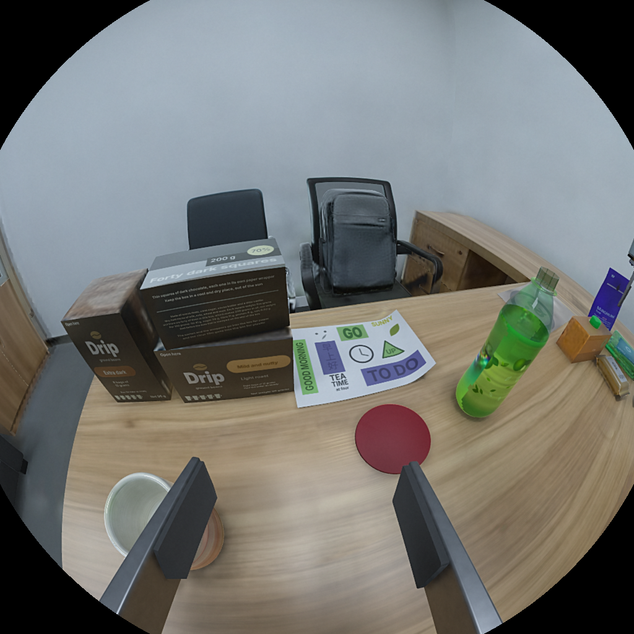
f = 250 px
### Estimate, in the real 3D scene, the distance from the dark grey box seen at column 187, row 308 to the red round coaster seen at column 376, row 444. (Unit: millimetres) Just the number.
231

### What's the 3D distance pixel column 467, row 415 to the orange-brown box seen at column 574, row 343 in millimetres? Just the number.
340

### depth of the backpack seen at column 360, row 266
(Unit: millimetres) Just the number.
1007

